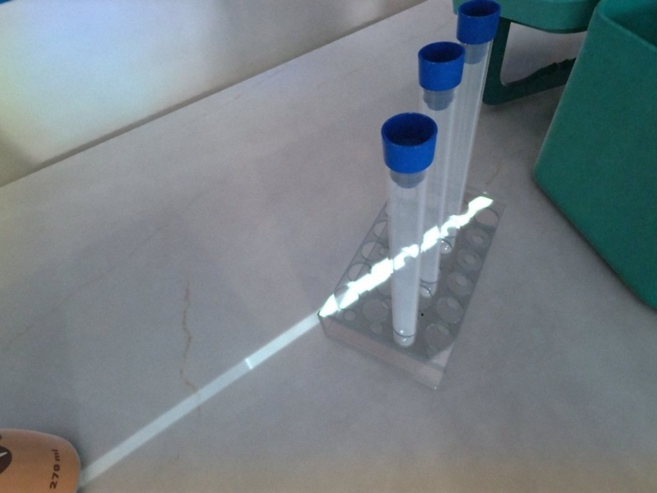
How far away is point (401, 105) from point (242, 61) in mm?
196

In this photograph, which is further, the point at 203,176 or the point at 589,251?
the point at 203,176

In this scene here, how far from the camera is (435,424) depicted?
0.660 feet

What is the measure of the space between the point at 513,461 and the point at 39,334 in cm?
31.5

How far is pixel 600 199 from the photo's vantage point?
0.227 metres

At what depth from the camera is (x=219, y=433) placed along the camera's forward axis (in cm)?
21.4

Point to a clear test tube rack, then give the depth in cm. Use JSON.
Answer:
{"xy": [351, 321], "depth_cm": 20.7}

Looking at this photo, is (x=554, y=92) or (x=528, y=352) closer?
(x=528, y=352)

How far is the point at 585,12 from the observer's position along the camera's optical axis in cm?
21.4

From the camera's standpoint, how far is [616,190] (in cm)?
21.3

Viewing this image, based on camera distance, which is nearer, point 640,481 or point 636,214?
point 640,481

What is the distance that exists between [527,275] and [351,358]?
0.437 ft

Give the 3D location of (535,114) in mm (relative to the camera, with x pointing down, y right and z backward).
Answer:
(-125, 196, -335)

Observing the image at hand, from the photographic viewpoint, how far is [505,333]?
0.735 feet

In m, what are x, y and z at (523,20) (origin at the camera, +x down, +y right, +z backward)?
(-0.156, 0.135, -0.245)

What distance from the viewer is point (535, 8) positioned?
0.230 meters

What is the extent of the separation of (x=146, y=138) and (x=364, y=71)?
0.244m

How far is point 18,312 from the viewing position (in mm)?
281
